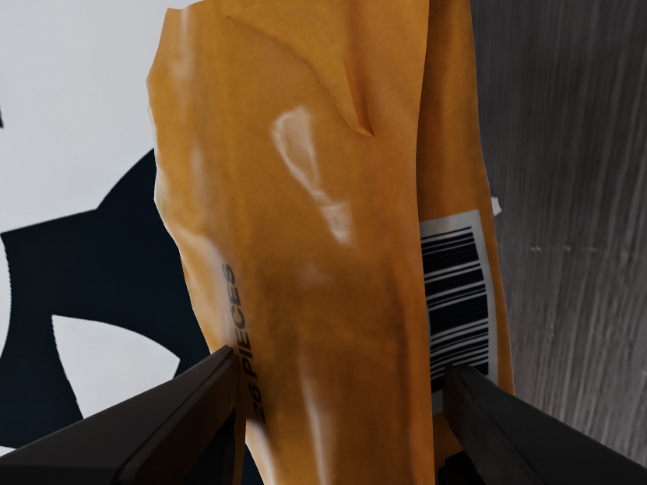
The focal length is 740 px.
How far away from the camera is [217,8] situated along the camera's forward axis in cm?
12.2

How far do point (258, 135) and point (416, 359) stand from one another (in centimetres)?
4.7

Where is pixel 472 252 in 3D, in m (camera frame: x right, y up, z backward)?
(0.028, -0.002, -0.137)

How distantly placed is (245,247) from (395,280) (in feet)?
0.091

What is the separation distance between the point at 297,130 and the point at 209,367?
0.046 meters

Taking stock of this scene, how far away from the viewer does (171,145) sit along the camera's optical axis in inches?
5.66

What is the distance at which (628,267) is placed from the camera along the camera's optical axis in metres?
0.221

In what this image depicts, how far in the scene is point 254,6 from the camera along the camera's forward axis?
119mm

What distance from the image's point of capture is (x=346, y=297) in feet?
0.441

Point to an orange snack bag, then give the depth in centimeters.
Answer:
[259, 130], 12.6 centimeters

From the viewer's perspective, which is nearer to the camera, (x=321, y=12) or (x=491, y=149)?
(x=321, y=12)

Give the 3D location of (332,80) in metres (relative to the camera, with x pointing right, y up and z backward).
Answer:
(0.001, 0.026, -0.119)

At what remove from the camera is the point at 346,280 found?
5.23 inches

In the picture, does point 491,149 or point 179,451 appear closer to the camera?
point 179,451

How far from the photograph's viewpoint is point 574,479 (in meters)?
0.087

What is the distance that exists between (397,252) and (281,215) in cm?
2.2

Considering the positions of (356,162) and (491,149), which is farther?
(491,149)

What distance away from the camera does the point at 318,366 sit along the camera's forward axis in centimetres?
14.0
